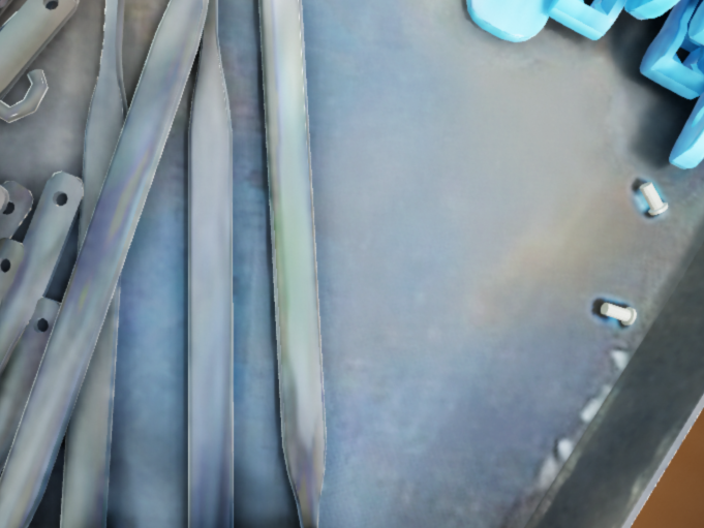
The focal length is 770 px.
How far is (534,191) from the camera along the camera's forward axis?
4.59 inches

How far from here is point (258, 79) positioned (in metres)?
0.112

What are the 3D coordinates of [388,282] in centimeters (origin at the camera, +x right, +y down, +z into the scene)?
(0.5, 0.3, 11.3)

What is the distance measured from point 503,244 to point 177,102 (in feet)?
0.168

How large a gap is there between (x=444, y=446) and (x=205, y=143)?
0.181ft

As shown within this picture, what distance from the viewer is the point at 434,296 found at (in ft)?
0.374

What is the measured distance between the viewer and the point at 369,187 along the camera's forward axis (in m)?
0.113

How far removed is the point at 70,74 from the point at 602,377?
0.089 metres

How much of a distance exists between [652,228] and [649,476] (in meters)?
0.038

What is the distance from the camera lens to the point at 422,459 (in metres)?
0.113

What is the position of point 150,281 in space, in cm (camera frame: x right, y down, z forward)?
(-2.9, 0.3, 10.8)

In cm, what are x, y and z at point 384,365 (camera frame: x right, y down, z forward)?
(0.5, 1.5, 11.2)

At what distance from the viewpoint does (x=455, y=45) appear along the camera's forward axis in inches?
4.57

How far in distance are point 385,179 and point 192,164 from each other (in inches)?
1.10

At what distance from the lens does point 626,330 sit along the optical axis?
0.386ft

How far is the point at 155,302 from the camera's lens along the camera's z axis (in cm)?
10.8

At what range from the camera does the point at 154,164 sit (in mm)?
102

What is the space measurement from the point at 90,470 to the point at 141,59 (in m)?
0.058
